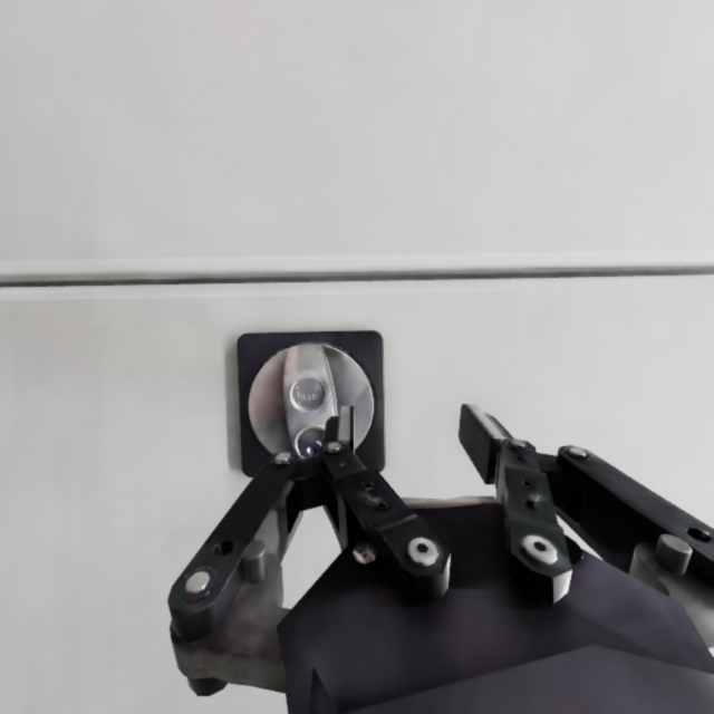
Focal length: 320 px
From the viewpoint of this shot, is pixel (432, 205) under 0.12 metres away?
no
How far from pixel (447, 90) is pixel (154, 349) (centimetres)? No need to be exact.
23 centimetres
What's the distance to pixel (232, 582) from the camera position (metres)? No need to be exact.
0.07 metres
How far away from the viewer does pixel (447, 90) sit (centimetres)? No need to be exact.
19 centimetres
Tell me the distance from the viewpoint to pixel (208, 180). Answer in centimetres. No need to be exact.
19 centimetres
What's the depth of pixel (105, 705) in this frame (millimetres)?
196 millimetres
